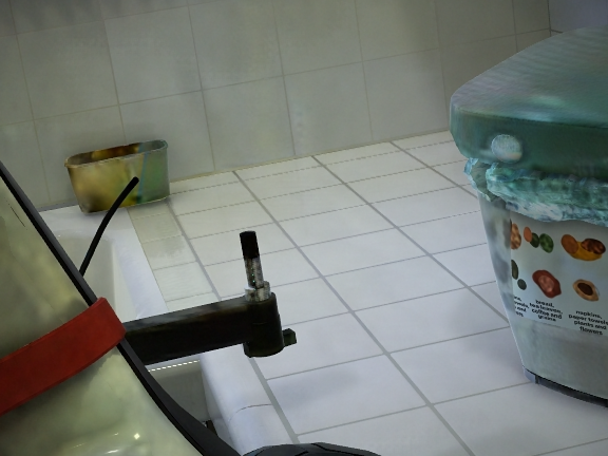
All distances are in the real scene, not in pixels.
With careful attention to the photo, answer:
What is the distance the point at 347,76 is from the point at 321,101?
50mm

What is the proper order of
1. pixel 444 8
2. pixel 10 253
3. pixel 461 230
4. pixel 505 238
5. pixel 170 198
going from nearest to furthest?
pixel 10 253 → pixel 505 238 → pixel 461 230 → pixel 170 198 → pixel 444 8

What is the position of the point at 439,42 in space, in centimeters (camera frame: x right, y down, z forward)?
(18.7, -25.6, 177.5)

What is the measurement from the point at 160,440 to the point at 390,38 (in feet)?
4.44

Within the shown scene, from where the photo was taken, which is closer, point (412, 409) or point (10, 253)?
point (10, 253)

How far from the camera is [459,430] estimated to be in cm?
90.4

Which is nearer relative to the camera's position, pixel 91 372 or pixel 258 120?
pixel 91 372

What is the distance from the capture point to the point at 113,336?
46.1cm

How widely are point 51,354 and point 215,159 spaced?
1.31 m

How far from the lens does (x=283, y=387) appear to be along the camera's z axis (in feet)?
3.34

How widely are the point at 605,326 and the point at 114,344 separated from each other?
1.654ft

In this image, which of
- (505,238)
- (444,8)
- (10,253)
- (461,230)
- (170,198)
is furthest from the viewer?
(444,8)

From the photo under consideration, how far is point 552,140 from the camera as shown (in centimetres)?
84.0

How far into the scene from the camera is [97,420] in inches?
17.99

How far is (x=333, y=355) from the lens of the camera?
1.07m

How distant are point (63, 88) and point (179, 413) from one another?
1252 millimetres

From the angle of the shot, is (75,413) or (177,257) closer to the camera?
(75,413)

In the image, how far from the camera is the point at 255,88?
5.684 feet

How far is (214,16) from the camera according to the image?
1.70 metres

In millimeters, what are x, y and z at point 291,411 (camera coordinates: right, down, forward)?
(-9, 139, 974)

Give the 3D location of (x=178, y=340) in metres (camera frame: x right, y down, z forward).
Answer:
(-0.079, 0.071, 0.818)

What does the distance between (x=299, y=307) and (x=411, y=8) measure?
0.69 metres

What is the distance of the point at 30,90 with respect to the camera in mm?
1666
